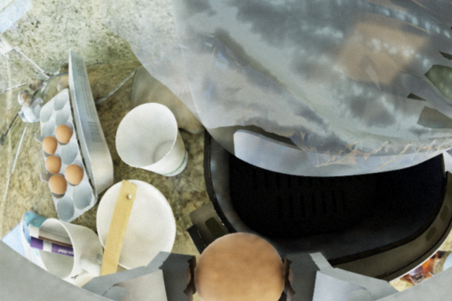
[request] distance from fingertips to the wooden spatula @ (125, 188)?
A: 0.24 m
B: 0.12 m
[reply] A
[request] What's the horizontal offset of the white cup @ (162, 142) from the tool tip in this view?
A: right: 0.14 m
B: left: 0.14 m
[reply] B
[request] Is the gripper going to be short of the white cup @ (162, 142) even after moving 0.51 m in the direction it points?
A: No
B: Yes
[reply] A
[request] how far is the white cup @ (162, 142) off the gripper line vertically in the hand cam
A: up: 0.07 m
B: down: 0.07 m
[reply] A
